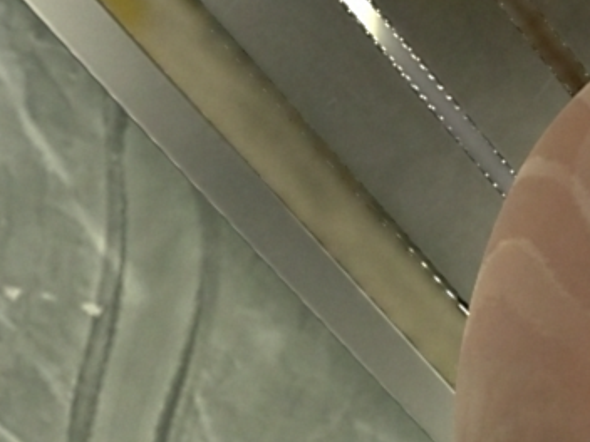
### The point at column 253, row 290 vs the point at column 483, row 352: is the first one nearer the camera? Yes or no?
no

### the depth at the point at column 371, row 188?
23.2 cm

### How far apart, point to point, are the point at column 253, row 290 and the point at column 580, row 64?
7.9 cm

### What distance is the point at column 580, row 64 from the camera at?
21.9 cm

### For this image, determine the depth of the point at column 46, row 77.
23.2 cm

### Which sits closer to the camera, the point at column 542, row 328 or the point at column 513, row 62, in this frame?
the point at column 542, row 328

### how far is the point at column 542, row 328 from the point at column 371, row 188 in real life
14.5 cm

